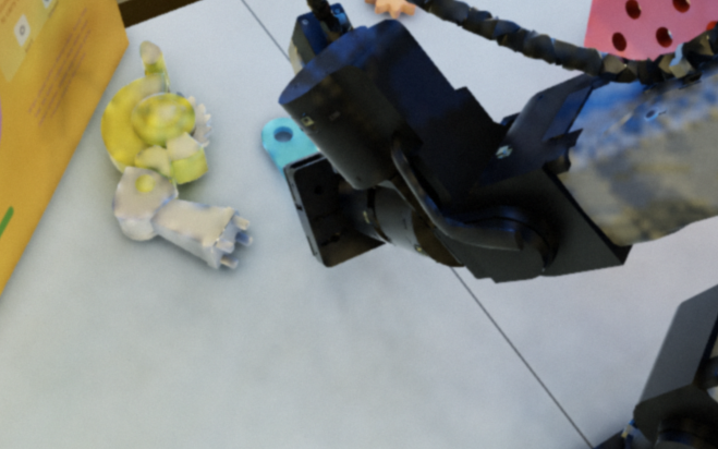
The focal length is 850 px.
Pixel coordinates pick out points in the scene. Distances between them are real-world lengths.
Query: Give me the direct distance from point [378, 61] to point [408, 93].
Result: Roughly 20 mm.
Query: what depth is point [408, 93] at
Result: Around 386 mm.
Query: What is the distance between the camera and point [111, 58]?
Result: Around 686 mm.
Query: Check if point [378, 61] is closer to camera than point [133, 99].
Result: yes
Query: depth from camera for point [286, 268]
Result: It's about 605 mm away.
